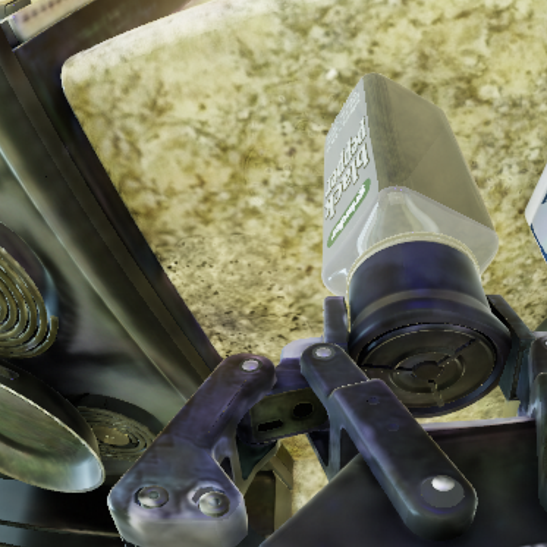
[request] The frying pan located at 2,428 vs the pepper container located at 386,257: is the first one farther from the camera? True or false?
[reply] true
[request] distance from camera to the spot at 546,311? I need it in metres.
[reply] about 0.431 metres
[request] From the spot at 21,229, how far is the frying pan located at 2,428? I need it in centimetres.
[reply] about 37.8 centimetres
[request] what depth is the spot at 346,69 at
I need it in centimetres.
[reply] about 28.6 centimetres
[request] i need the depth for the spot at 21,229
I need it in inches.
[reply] about 13.4 inches
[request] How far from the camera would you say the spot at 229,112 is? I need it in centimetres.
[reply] about 31.4 centimetres
